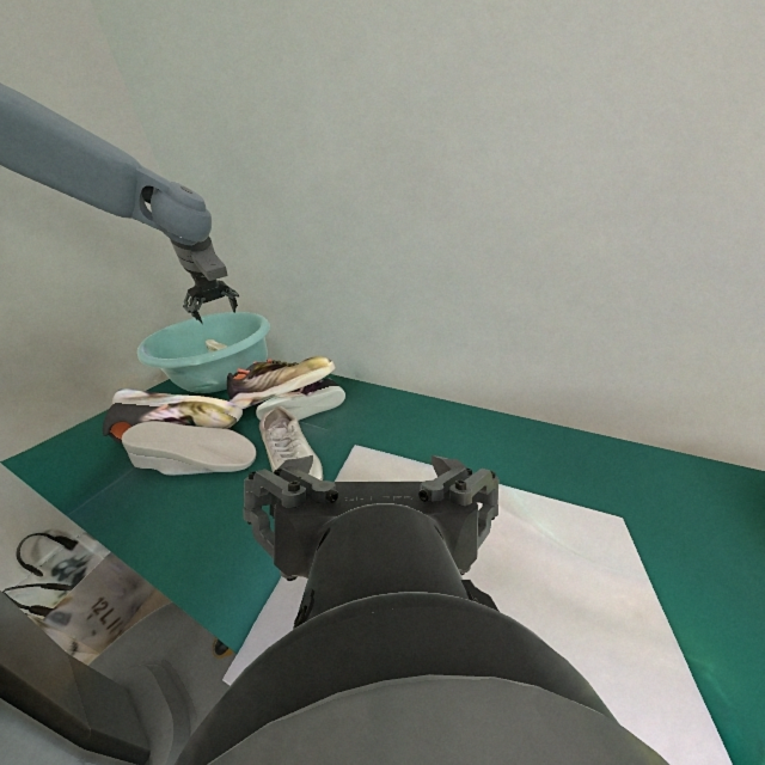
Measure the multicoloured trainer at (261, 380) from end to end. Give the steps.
True size ≈ 27.0 cm
Edge pixels: (227, 393), (324, 357)
Apparent size = √((324 - 227)² + (393 - 357)²) = 103 px
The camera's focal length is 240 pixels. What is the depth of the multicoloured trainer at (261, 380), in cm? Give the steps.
Distance = focal length · true size / apparent size = 240 · 27.0 / 103 = 62.9 cm
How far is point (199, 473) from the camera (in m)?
0.522
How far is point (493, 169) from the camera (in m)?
0.528
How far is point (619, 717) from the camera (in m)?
0.256
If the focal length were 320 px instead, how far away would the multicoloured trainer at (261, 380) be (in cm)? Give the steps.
Distance = focal length · true size / apparent size = 320 · 27.0 / 103 = 83.9 cm
